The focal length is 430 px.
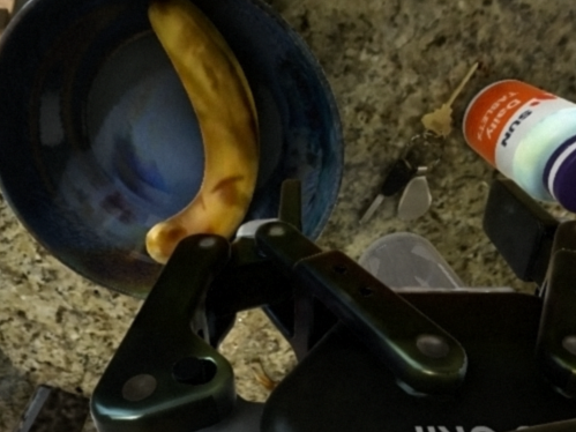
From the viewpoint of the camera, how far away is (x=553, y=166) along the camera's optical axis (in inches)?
8.27

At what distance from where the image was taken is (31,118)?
0.249m

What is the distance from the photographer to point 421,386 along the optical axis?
0.227ft

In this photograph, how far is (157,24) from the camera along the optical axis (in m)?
0.220

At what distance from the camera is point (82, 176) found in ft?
0.918

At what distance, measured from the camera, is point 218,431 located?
7.3cm

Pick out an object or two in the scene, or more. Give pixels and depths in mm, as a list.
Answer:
- ripe banana (227, 124): 245 mm
- pill bottle (493, 123): 256 mm

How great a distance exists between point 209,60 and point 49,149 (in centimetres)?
11.5

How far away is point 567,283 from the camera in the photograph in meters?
0.087

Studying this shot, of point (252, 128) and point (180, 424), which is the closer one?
point (180, 424)

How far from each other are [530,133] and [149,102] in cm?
22.0

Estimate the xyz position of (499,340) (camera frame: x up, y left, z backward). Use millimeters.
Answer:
(-24, -41, -82)

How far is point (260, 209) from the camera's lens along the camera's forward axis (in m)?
0.302

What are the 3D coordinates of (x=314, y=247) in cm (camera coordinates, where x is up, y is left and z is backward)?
(-0.8, -0.7, -10.9)

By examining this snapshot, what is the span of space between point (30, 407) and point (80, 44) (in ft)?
1.022

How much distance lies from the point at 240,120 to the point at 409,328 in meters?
0.193

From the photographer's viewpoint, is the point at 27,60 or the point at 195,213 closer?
the point at 27,60

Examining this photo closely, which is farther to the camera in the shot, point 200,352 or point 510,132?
point 510,132
